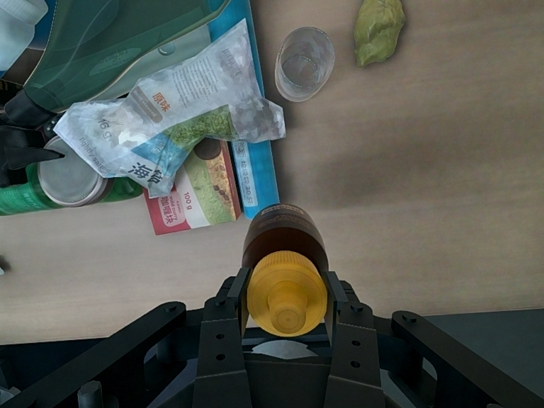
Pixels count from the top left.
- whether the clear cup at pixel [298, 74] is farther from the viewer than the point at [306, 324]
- yes
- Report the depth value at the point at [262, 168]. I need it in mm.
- 283mm
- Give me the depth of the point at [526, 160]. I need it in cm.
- 30.6cm
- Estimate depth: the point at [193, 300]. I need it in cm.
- 37.0cm
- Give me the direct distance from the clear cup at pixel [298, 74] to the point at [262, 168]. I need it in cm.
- 11.0cm
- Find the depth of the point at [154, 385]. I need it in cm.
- 9.3cm
